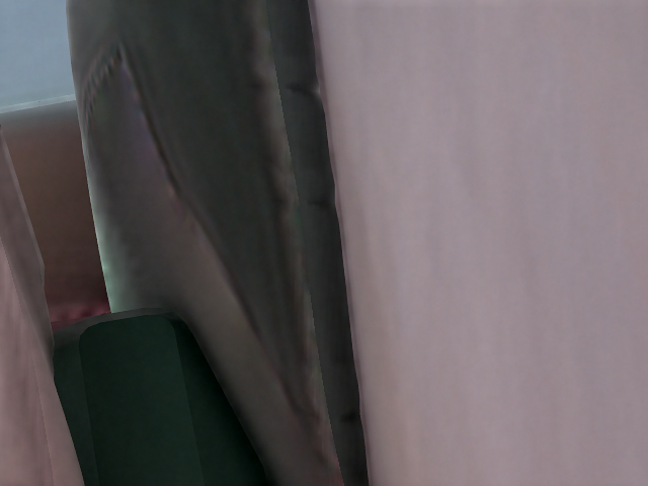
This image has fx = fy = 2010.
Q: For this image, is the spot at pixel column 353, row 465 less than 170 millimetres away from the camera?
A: nope
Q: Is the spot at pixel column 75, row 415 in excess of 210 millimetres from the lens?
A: yep
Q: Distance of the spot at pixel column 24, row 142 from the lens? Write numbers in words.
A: nine hundred one millimetres
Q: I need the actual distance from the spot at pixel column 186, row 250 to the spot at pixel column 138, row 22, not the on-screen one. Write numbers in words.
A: fifty-four millimetres
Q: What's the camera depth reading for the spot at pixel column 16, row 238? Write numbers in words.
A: four hundred sixty-two millimetres
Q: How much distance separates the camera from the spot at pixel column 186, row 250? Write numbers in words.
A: four hundred sixty-four millimetres
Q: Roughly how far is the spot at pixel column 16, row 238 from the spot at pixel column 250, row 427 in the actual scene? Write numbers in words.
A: seventy millimetres
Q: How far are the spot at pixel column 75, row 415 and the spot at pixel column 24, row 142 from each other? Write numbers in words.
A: four hundred fifty millimetres
